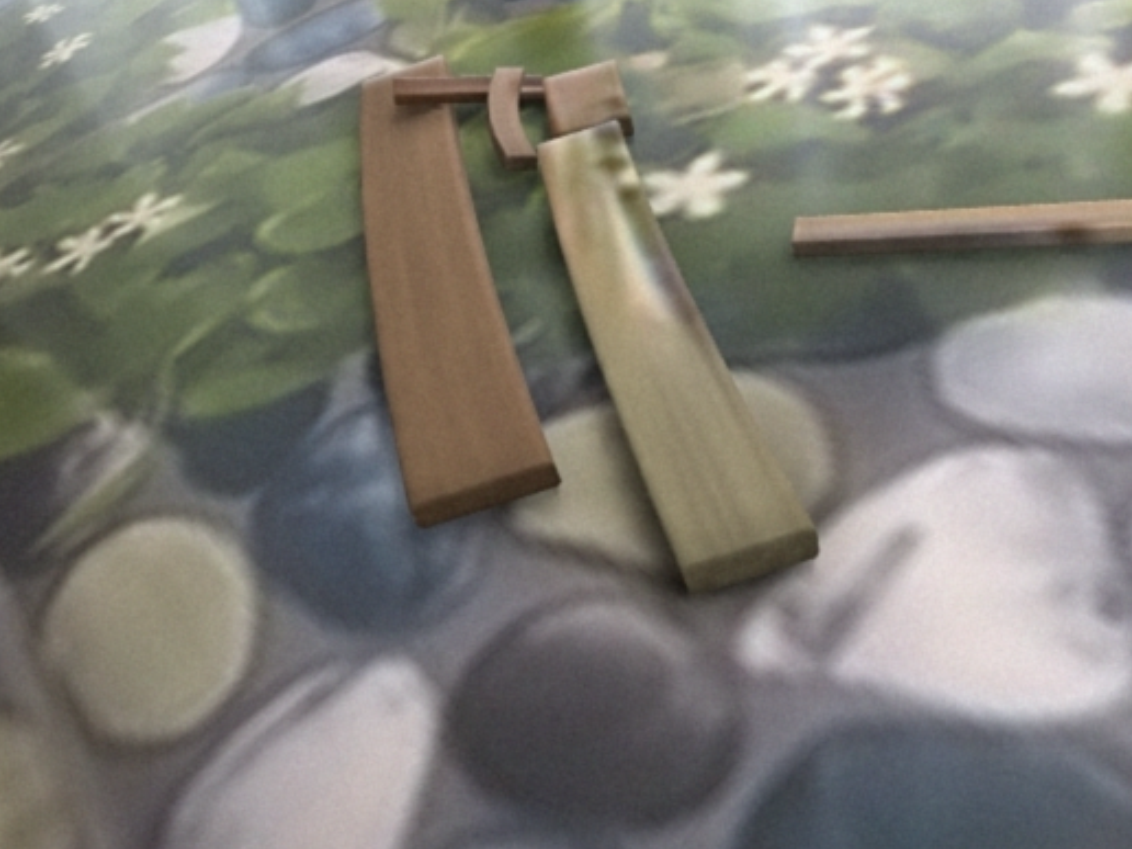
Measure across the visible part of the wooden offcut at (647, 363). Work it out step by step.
Real size ~ 1.9 cm
Edge pixels: (605, 382), (710, 337)
Size in pixels = sqrt((710 - 605)**2 + (382 - 337)**2) = 114 px
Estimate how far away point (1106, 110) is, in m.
0.210
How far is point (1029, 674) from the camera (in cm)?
13.1
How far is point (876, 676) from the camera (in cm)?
13.6
